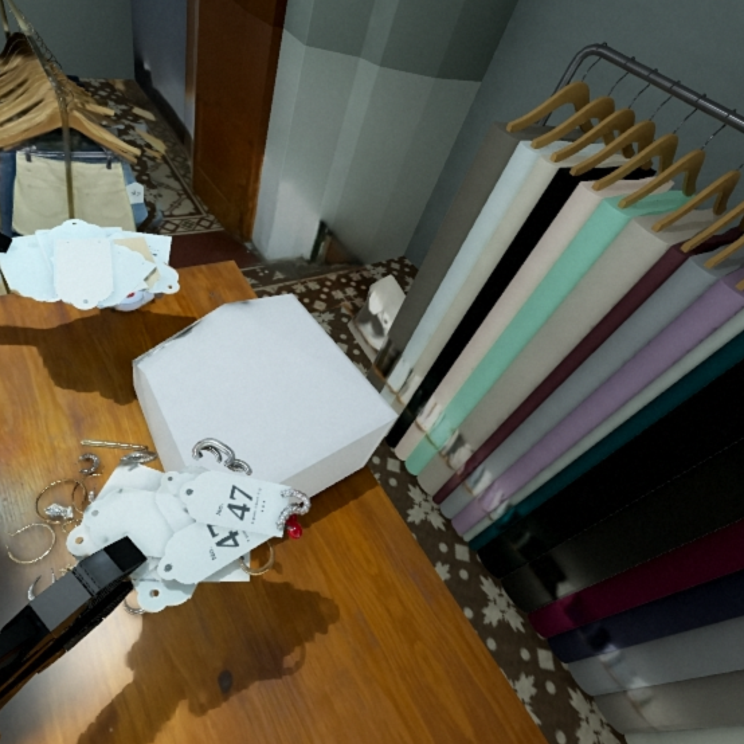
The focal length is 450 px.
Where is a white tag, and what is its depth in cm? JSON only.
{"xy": [188, 556], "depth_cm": 37.9}
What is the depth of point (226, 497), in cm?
41.5
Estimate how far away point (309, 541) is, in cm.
64.1
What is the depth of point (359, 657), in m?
0.56
